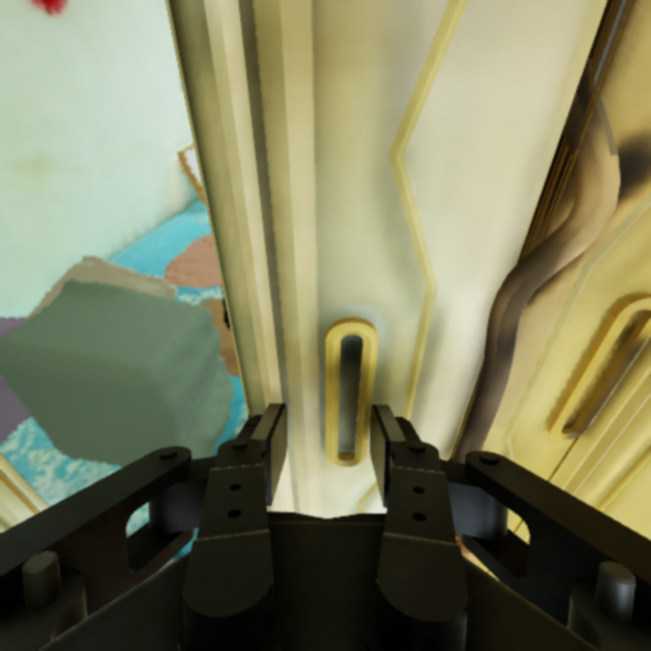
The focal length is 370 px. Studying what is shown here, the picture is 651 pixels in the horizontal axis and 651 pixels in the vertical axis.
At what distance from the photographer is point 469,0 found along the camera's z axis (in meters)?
0.08

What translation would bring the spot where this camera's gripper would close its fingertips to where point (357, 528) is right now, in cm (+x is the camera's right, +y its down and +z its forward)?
(0.5, -0.2, -7.2)

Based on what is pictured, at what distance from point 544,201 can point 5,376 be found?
201mm

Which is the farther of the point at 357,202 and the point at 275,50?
the point at 357,202

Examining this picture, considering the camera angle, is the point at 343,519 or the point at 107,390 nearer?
the point at 343,519

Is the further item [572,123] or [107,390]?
[107,390]

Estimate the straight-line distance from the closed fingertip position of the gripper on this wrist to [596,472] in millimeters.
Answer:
175

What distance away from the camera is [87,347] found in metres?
0.13

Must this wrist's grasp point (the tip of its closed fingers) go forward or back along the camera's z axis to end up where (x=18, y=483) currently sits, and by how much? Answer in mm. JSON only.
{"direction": "forward", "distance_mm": 48}

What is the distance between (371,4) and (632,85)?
75 millimetres

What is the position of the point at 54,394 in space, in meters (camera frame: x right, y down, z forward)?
(-0.106, 0.027, 0.145)

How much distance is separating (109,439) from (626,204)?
0.21 meters

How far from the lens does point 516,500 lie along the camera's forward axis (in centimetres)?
8.5

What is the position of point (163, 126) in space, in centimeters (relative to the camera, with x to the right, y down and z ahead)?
(-3.5, -4.4, 8.2)

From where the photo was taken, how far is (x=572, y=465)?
203mm

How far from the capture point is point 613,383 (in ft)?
0.53

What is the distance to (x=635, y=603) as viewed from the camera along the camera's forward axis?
0.205 ft

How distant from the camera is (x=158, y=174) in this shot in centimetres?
8.8

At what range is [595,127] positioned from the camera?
9.6 cm

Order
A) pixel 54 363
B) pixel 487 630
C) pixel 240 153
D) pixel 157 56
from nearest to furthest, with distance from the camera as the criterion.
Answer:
pixel 487 630 → pixel 157 56 → pixel 240 153 → pixel 54 363

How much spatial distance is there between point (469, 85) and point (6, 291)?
14.3 cm

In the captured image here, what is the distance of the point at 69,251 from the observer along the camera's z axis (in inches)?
4.10

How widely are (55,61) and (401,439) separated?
12.6cm

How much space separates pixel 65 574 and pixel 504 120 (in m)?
0.14

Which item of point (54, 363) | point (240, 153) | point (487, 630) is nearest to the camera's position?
point (487, 630)

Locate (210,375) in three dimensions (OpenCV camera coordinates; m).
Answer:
(-0.040, 0.017, 0.129)

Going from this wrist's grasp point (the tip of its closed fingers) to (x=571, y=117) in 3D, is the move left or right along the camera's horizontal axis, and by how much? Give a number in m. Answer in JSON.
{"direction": "right", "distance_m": 0.063}
